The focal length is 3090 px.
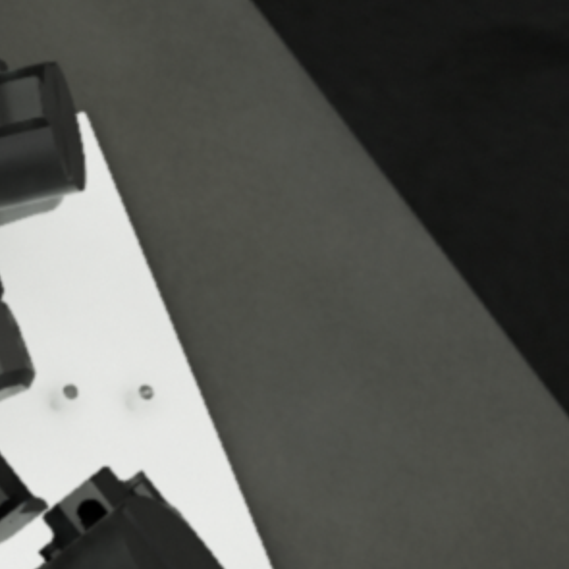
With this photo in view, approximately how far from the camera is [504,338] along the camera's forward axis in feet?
5.404

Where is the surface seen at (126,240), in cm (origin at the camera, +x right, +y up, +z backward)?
(-8.0, 2.2, -156.1)

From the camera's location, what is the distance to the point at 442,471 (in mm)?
1601

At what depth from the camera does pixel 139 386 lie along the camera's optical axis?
153.4 centimetres

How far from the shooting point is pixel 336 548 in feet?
5.110

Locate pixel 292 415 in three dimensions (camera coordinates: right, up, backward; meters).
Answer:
(0.004, -0.067, -1.575)

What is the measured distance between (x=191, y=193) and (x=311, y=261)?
0.239 feet

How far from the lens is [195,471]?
1530 millimetres

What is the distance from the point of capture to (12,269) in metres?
1.528

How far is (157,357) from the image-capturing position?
154.4 centimetres

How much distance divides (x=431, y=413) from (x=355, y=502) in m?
0.070

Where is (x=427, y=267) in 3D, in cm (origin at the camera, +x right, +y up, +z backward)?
(7.6, 0.9, -164.3)

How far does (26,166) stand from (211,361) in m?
0.310

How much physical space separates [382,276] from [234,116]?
115mm

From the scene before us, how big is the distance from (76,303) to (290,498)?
146mm

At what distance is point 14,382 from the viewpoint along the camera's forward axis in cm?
138.0

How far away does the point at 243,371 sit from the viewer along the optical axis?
1.572 m
